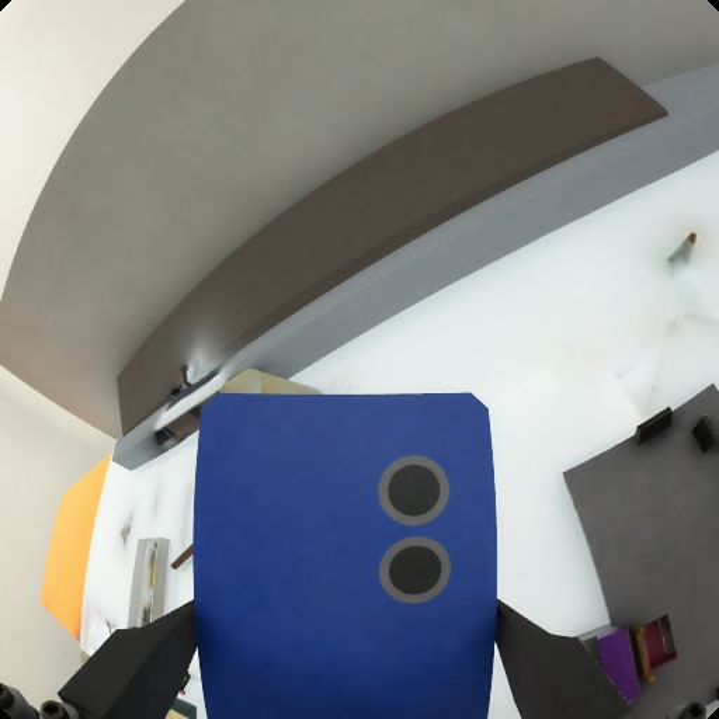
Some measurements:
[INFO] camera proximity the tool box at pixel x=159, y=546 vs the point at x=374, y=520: point at x=374, y=520
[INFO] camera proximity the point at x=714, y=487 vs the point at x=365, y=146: point at x=714, y=487
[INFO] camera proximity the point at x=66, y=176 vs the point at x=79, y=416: point at x=66, y=176
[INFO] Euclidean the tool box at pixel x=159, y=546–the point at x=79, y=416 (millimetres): 593
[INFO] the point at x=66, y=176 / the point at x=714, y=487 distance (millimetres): 752
